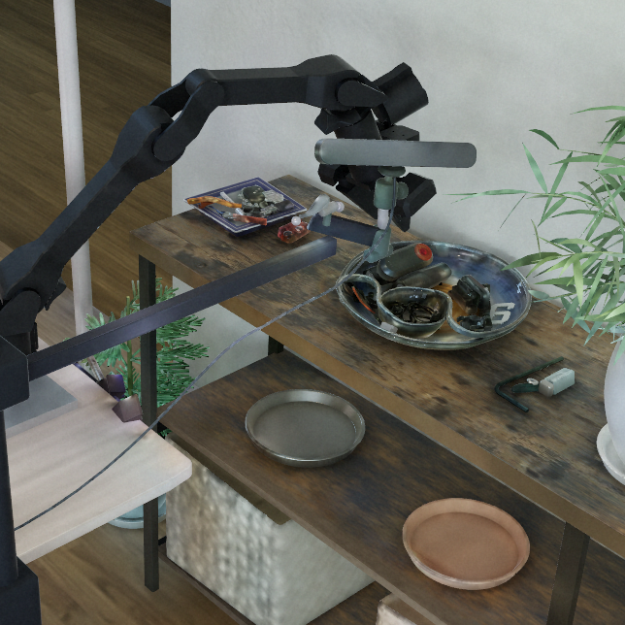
### If I'm looking through this camera, how far away is the round metal dish @ (x=308, y=442) in cm? No need to be exact. Spell it out.
two hundred nineteen centimetres

### Depth difference? the clay saucer @ (x=486, y=532) vs. the spot at (x=484, y=455). I need it in cm. No need to be exact. Spell it out.
thirty-eight centimetres

### What's the distance from my viewpoint to the spot at (x=539, y=548) in cm? No need to be exact. Spell it out.
two hundred centimetres

